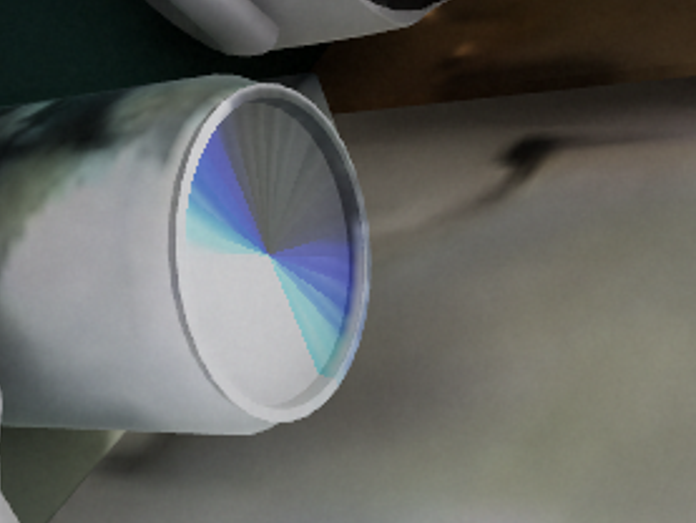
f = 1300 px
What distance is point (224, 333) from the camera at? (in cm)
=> 22.4
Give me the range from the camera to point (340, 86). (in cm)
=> 42.2
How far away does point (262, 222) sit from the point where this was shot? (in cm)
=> 23.4
